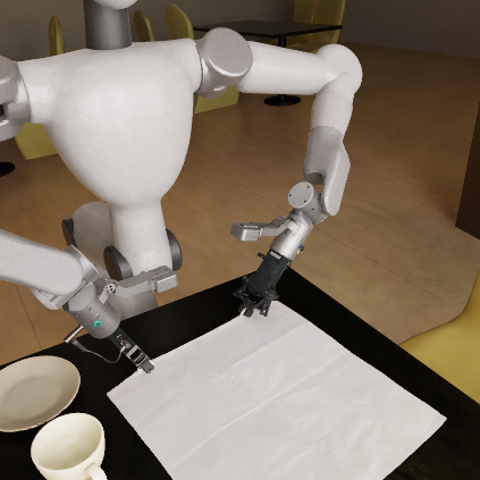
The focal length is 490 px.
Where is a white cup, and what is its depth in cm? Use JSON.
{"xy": [64, 452], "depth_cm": 75.4}
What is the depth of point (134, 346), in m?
0.829
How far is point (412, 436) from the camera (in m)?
0.759
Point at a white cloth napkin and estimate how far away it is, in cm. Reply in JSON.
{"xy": [251, 432], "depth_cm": 76.8}
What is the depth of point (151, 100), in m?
0.849
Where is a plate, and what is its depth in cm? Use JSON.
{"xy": [38, 387], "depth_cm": 88.4}
